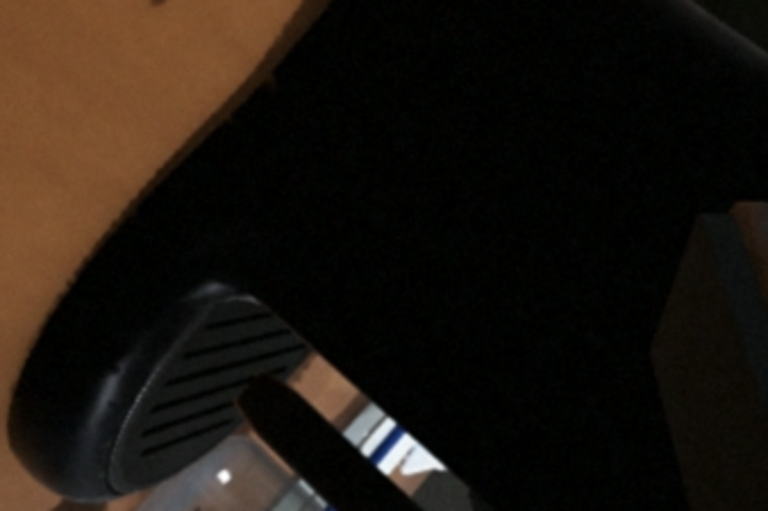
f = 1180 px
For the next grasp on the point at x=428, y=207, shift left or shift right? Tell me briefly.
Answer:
Right for the point at x=428, y=207.
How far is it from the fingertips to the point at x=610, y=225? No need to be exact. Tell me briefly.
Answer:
About 18 cm from the point at x=610, y=225.
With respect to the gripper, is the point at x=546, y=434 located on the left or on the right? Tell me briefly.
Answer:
For the point at x=546, y=434, it's right.
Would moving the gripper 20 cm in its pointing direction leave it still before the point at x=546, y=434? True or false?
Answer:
False
